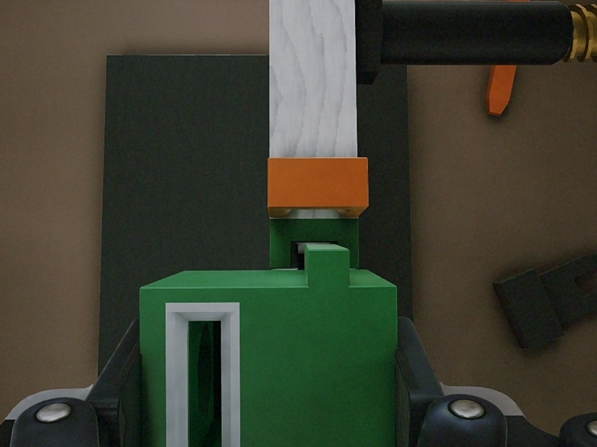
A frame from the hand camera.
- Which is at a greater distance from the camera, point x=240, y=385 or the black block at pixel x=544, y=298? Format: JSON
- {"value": "black block at pixel x=544, y=298"}
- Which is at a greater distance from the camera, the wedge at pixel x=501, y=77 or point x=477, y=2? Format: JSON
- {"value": "wedge at pixel x=501, y=77"}
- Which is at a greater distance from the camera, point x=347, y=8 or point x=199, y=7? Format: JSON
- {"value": "point x=199, y=7"}
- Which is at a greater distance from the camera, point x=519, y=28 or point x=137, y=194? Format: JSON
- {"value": "point x=137, y=194"}
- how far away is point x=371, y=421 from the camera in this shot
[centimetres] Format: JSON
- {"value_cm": 11.9}
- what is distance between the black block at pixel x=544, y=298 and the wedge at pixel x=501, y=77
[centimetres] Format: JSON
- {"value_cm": 13.0}
